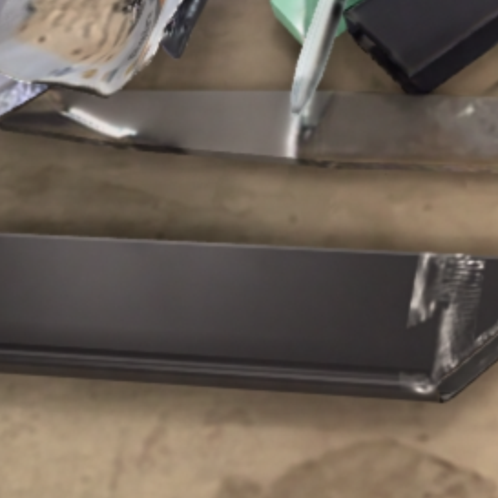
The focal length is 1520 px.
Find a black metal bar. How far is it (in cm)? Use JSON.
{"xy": [383, 327], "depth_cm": 43.4}
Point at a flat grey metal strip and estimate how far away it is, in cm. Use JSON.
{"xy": [146, 114], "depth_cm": 50.3}
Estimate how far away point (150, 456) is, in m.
0.442
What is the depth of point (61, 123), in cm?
50.7
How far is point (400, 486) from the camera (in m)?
0.425
